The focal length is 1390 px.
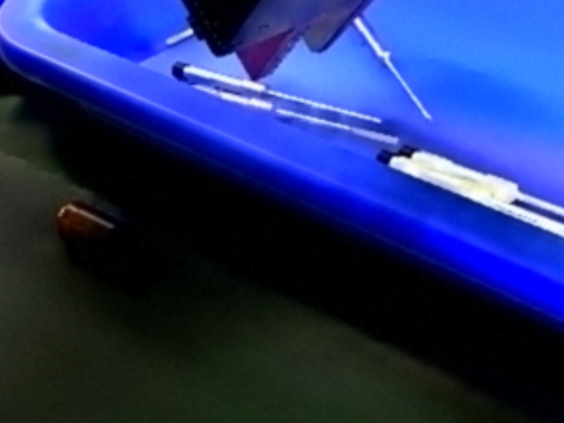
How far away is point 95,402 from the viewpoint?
1.141 feet

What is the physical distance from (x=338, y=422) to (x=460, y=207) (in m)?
0.060

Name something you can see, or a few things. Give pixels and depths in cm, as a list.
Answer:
- pin (364, 28): 50.7 cm

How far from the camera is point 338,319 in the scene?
37.3 centimetres

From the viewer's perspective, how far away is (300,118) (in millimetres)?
458

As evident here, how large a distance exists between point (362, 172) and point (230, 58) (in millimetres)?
160

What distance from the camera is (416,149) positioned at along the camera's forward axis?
0.428 meters

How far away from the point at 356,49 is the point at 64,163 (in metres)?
0.117

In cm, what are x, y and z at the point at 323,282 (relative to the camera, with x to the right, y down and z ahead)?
(1.2, 2.0, 38.9)

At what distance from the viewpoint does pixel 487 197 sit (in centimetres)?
40.3

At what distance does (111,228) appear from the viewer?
39.7cm

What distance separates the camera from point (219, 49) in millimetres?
351

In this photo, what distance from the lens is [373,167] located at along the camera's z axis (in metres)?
0.363

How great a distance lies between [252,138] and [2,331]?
86mm

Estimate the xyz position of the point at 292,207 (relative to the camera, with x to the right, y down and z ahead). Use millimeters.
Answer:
(3, -1, 418)
